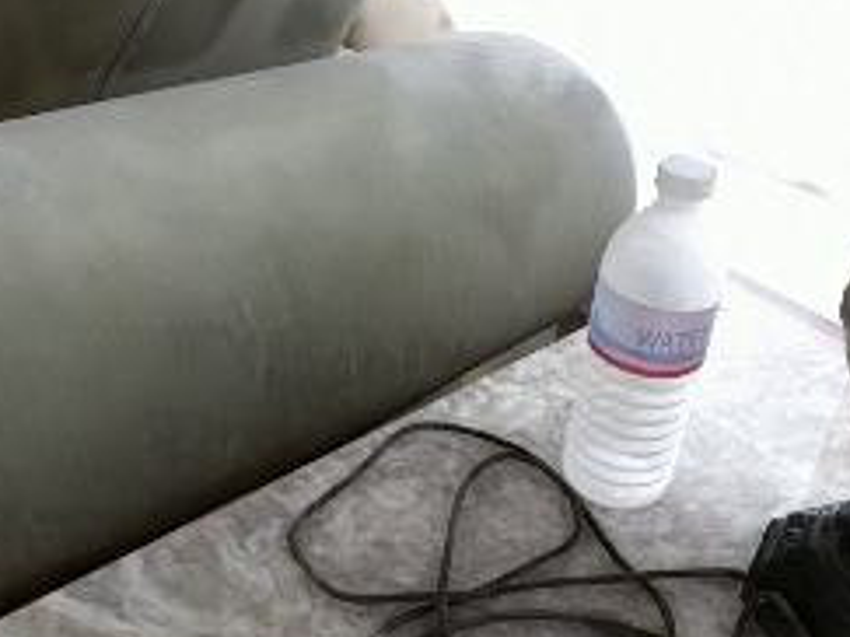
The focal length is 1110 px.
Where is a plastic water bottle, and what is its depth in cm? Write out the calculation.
Pixel: (641, 393)
Endpoints: (587, 338), (702, 363)
Apparent size = sqrt((702 - 587)^2 + (363 - 338)^2) = 118 px
Physical size ≈ 6.0 cm
Depth = focal length * physical size / apparent size = 1110 * 6.0 / 118 = 56.4 cm
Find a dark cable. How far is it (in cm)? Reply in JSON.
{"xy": [631, 628], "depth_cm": 52.7}
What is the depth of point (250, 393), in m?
0.57
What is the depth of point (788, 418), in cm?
70.8
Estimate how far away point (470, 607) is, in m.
0.54
